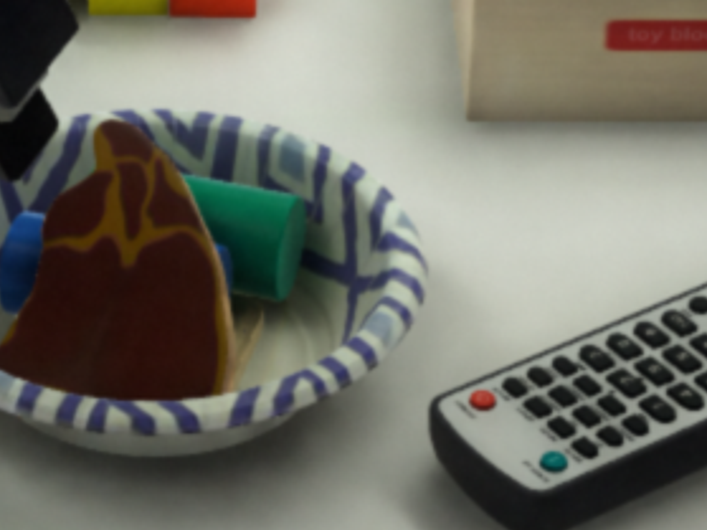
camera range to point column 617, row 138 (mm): 1006
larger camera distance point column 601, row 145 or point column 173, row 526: point column 601, row 145
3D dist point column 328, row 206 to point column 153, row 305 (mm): 75
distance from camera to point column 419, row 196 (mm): 977
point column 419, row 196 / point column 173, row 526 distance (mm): 171
